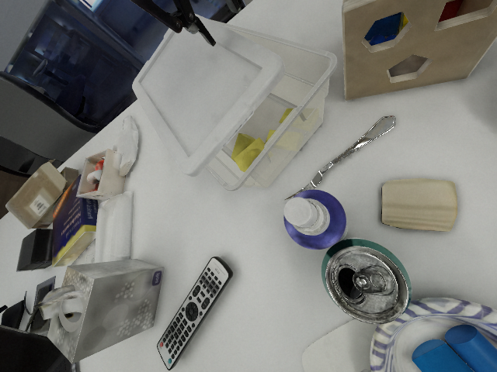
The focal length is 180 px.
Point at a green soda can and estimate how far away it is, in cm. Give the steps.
Pixel: (359, 270)
Endpoints: (339, 308), (393, 254)
Apparent span = √((393 - 339)² + (308 - 254)²) = 76 px
Physical span ≈ 6.0 cm
Distance = focal length · physical span / apparent span = 180 · 6.0 / 76 = 14.2 cm
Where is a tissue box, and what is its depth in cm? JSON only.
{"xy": [91, 312], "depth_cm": 28.8}
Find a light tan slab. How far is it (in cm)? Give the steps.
Pixel: (409, 208)
Endpoints: (417, 229), (420, 178)
Apparent span = √((420 - 417)² + (229 - 178)²) = 51 px
Physical span ≈ 6.4 cm
Distance = focal length · physical span / apparent span = 180 · 6.4 / 51 = 22.6 cm
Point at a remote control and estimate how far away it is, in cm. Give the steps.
Pixel: (189, 321)
Endpoints: (163, 360), (225, 261)
Apparent span = √((225 - 163)² + (360 - 261)²) = 117 px
Physical span ≈ 20.8 cm
Distance = focal length · physical span / apparent span = 180 · 20.8 / 117 = 32.0 cm
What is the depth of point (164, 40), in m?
0.386
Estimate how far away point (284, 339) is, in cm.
26.3
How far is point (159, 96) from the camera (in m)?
0.353
